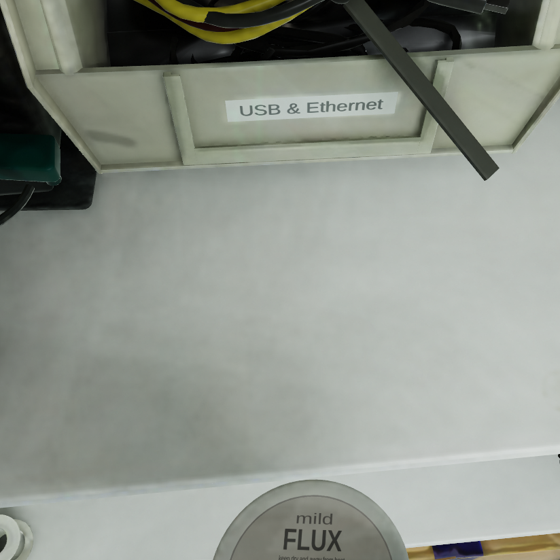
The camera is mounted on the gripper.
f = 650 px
> For this image, is the camera closer to pixel 434,418 or not, when compared with pixel 168,510? (yes/no)
yes
> More than 10 centimetres between the camera and pixel 518,434? (yes/no)
yes
> i need the depth for pixel 30,297
In cm, please. Roughly is fine.
30 centimetres
> Can you tell how far pixel 278,119 is from the camera in cm? Roughly is fine.
27 centimetres
